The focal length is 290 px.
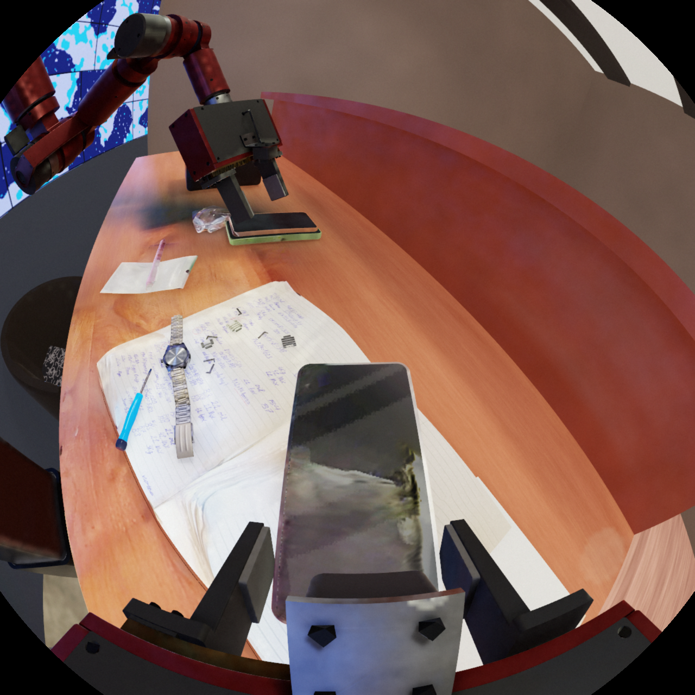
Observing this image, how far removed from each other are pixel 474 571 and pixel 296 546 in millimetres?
79

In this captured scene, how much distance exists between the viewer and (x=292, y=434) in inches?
6.26

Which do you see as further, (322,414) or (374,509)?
(322,414)

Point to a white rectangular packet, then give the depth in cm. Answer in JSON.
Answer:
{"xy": [120, 282], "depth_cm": 31.5}

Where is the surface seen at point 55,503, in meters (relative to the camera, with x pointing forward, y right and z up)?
(0.241, -0.453, -0.242)

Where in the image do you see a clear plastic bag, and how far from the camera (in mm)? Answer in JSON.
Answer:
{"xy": [205, 215], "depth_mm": 438}

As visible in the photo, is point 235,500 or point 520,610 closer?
point 520,610

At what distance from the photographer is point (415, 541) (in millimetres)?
112

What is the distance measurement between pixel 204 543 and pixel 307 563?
0.307 feet

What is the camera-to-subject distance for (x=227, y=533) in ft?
0.519

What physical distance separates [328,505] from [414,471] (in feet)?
0.155

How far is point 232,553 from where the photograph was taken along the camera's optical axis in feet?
0.277

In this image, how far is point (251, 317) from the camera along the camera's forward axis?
32.1 centimetres

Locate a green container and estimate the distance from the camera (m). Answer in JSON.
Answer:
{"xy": [303, 237], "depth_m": 0.474}

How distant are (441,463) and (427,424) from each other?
4.0 cm

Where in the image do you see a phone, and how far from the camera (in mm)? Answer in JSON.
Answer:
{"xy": [271, 223], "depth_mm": 459}

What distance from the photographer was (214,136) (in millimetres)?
245

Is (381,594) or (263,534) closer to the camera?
(381,594)

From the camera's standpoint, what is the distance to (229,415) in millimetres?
227

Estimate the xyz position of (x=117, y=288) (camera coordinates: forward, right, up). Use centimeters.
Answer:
(30.7, -31.3, 8.0)

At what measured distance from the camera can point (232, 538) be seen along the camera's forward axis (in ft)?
0.515

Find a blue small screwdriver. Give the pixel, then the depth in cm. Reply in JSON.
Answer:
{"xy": [133, 408], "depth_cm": 20.4}

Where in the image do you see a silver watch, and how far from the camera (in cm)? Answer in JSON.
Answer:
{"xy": [180, 357], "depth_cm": 25.4}
